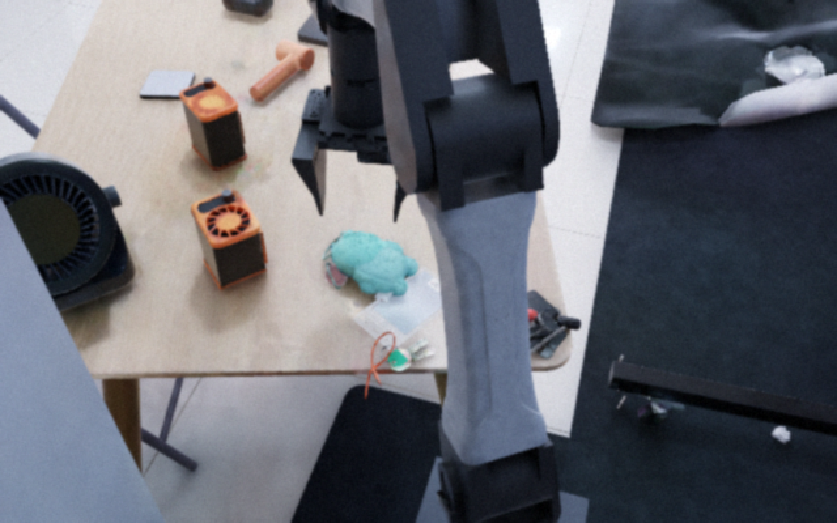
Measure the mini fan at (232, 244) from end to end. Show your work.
Actual size ≈ 10.5 cm
Endpoints: (212, 196), (247, 278)
Apparent size = sqrt((247 - 212)^2 + (278 - 196)^2) = 89 px
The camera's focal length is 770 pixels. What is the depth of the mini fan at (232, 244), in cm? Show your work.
Depth = focal length * actual size / apparent size = 770 * 10.5 / 89 = 90.8 cm
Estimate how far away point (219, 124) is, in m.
1.01
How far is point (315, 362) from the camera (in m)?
0.85
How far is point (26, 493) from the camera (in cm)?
68.7
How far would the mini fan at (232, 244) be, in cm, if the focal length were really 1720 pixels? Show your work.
Depth = focal length * actual size / apparent size = 1720 * 10.5 / 89 = 202.9 cm
